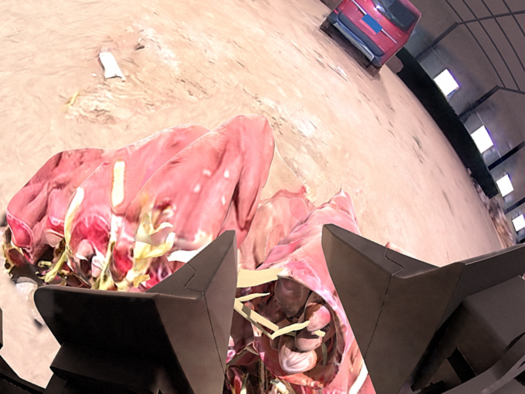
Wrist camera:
Moving straight along its axis, the tool tip reaches the level of the point at (171, 172) after 189 millimeters.
Projected onto the approach axis, the distance from the fingertips to the point at (232, 177) comes to 194 millimeters.
The point at (335, 223) is located 198 millimeters from the end effector's fingertips.
For the fingers to line up with the point at (232, 177), the hand should shift 31 millimeters left.
